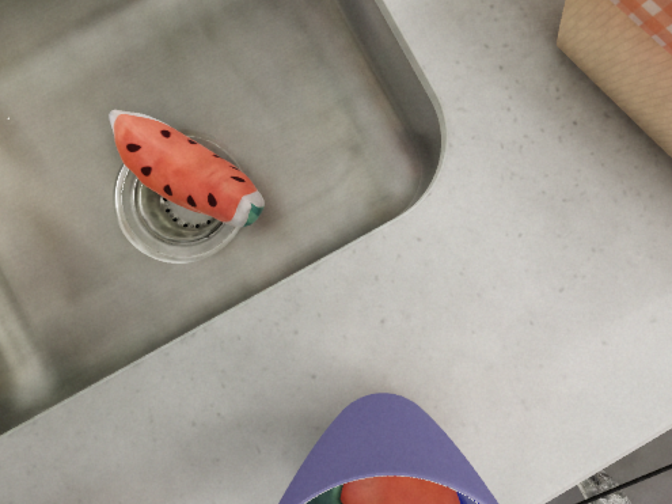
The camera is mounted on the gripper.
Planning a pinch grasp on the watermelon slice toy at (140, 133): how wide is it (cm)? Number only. 5.2
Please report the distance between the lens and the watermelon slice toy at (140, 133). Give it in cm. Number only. 27.9
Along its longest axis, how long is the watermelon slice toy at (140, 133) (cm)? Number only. 12.9
